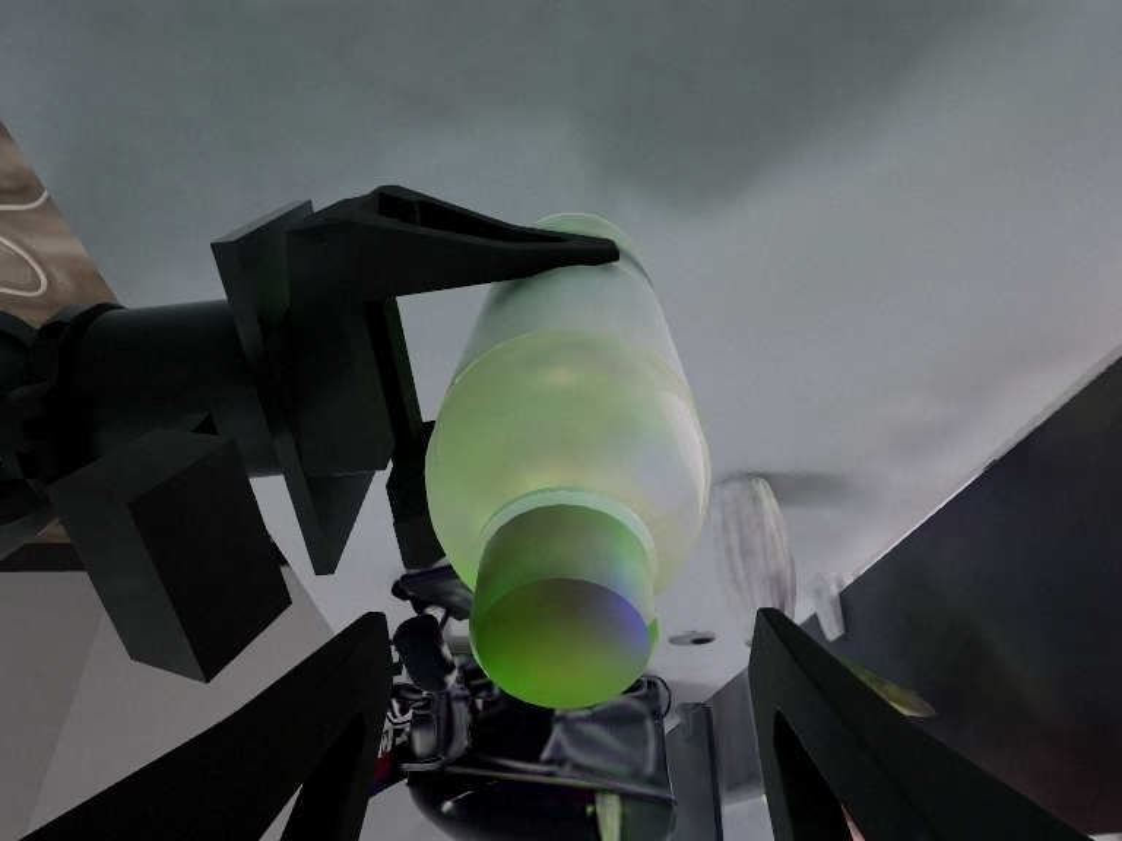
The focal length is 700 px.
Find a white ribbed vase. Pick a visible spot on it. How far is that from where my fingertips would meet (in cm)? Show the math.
Where the fingertips would meet: at (568, 639), depth ≈ 11.2 cm
White ribbed vase: at (761, 530), depth ≈ 53.6 cm
Ahead = object depth - fingertip depth = 53.6 - 11.2 = 42.4 cm
Right of the fingertips ≈ 15.4 cm
Down from the fingertips ≈ 5.0 cm
Total distance = √(ahead² + right² + down²) = √(42.4² + 15.4² + 5.0²) = 45.4 cm
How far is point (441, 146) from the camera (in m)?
0.311
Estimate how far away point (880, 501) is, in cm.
61.6
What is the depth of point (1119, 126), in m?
0.308
